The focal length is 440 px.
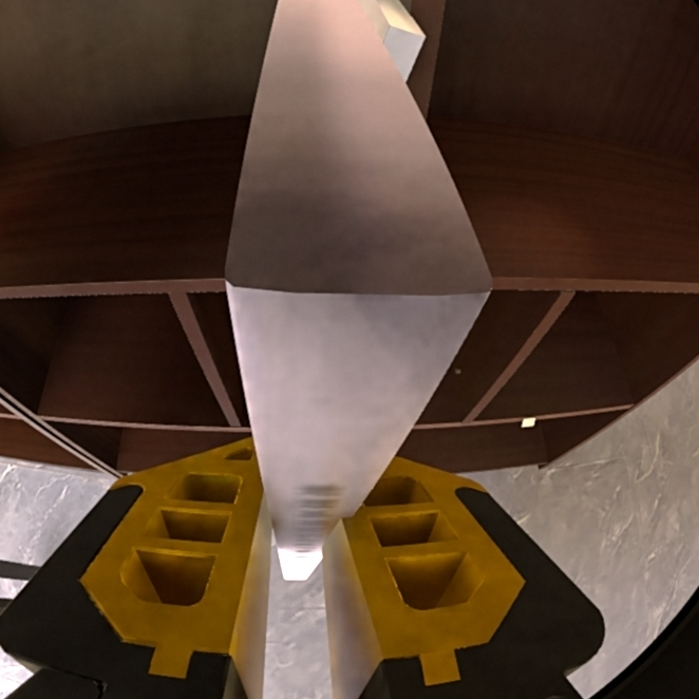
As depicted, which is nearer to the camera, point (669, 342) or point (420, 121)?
point (420, 121)

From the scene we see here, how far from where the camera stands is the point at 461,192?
1.424 feet

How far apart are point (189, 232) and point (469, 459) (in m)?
0.943

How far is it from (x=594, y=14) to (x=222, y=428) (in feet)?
2.679

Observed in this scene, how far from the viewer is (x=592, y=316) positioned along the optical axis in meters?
0.860

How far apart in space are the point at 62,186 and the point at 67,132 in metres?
0.128

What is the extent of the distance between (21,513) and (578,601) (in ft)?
4.682

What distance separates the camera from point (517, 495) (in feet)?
3.675

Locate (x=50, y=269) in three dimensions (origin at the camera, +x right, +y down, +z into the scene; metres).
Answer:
(-0.296, -0.075, 0.355)

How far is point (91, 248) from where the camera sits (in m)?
0.371

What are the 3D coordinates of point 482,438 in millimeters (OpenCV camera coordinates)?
(359, 242, 1129)

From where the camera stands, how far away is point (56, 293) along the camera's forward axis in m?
0.357

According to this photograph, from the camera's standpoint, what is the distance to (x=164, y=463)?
1.028m

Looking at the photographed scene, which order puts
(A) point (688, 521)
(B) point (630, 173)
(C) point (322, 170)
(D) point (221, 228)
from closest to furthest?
(C) point (322, 170)
(D) point (221, 228)
(B) point (630, 173)
(A) point (688, 521)

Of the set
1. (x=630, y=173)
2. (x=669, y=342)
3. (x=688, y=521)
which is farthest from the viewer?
(x=688, y=521)

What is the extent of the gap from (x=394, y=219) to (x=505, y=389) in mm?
796

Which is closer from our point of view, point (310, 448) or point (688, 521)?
point (310, 448)

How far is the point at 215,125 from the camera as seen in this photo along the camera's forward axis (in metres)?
0.480

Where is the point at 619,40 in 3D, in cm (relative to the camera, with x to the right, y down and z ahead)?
(36.8, -38.8, 39.2)

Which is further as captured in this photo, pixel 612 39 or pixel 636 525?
pixel 636 525

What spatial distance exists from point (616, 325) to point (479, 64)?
632mm

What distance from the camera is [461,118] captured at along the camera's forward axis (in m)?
0.515

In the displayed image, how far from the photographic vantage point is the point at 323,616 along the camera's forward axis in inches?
37.15
